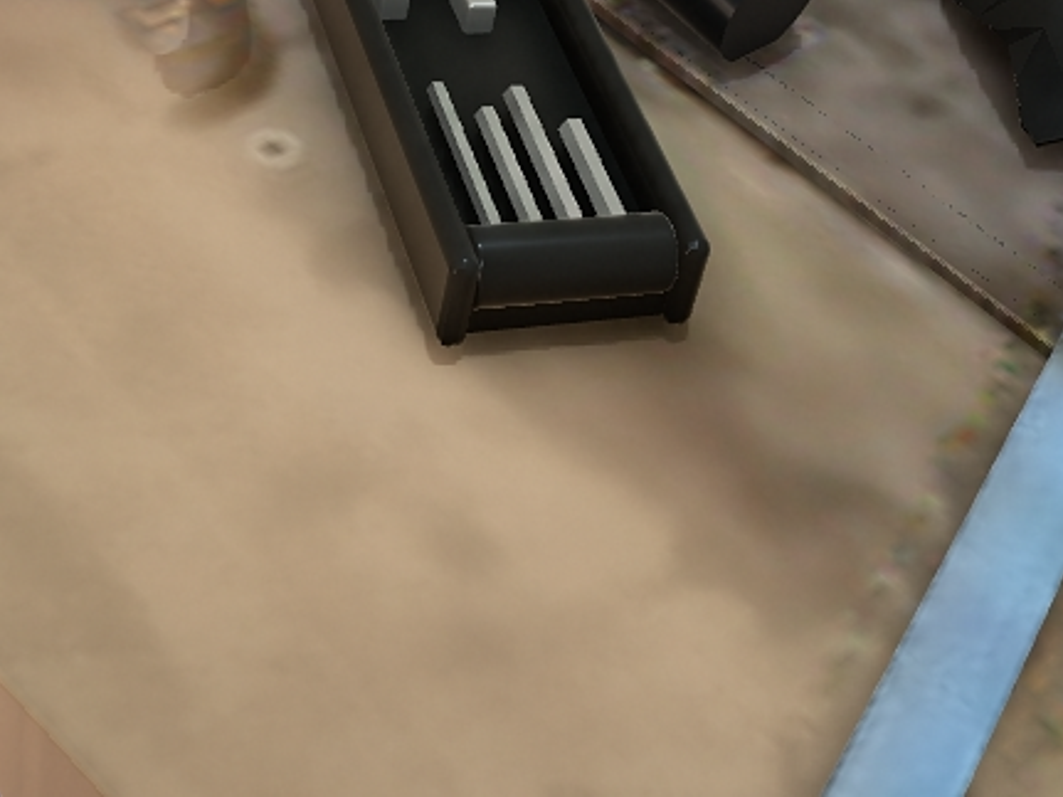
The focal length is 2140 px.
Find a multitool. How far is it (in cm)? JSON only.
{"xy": [509, 240], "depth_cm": 27.5}
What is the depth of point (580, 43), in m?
0.311
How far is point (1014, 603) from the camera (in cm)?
26.1
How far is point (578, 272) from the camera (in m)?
0.278
